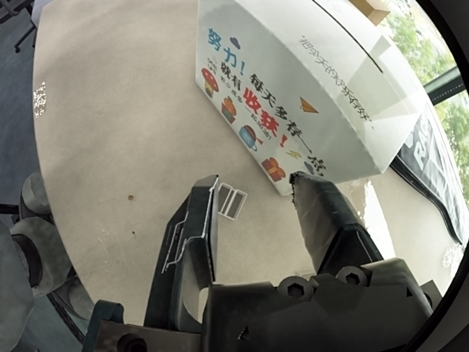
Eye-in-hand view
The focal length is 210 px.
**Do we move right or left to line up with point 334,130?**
right

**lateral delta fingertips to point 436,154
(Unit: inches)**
right: 15.1

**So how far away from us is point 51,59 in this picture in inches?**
8.0

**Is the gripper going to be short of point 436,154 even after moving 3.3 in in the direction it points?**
yes

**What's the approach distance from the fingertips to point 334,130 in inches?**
0.3

